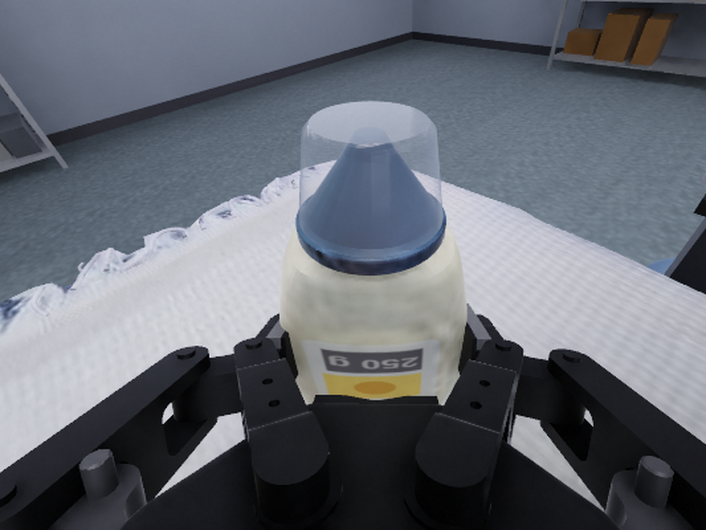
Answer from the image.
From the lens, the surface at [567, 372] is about 4 inches away.
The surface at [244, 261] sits 13 inches from the camera.
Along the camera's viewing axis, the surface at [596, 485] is 3 inches out.
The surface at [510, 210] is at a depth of 13 inches.
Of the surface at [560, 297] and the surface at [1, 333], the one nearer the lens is the surface at [560, 297].
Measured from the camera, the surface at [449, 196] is 15 inches away.
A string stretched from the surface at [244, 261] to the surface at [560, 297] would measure 11 inches.
